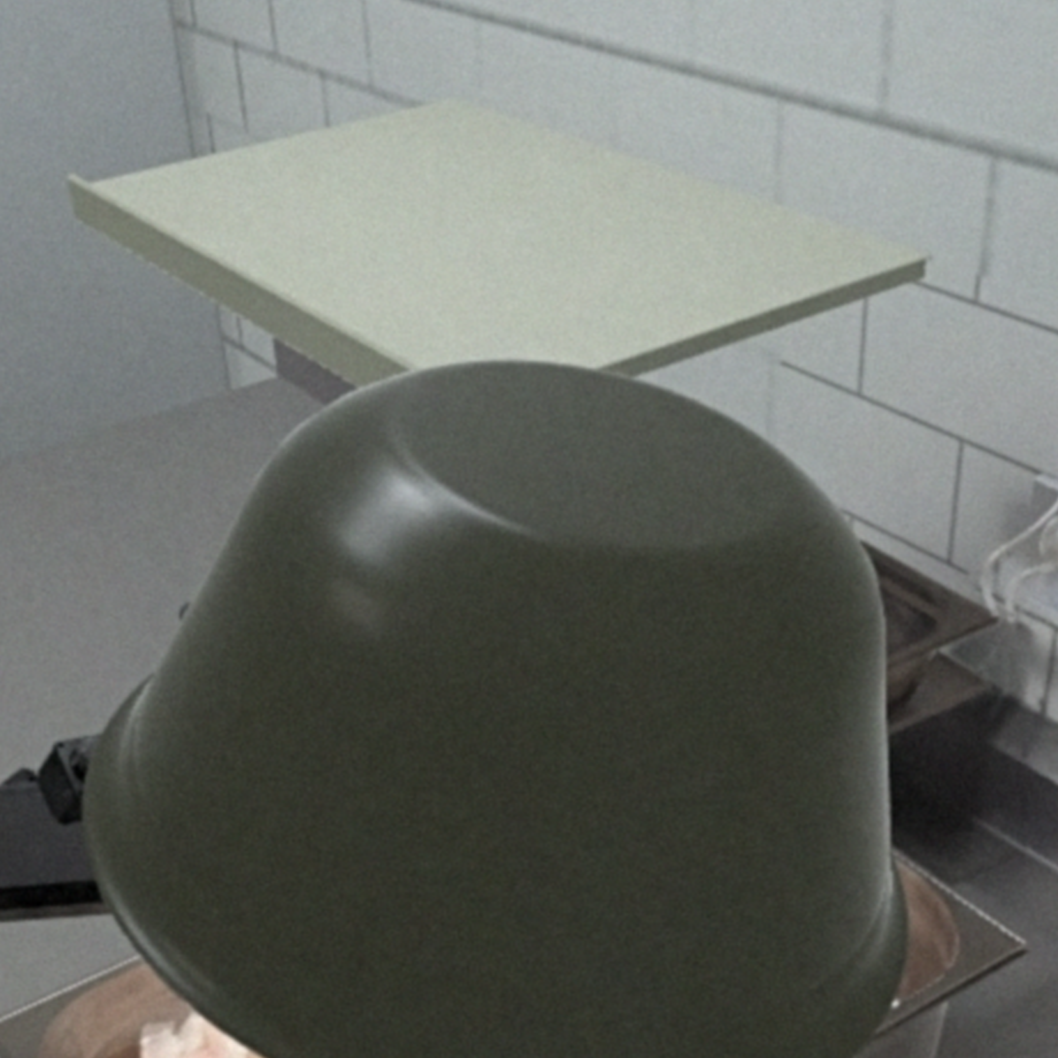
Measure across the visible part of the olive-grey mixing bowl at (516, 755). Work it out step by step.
Physical size ~ 24.1 cm
Opposite edges: (94, 752), (887, 752)
Size in the image = 887 - 94 = 793 px
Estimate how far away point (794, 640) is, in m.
0.43
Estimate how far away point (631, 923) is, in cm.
42.7
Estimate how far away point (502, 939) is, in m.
0.42
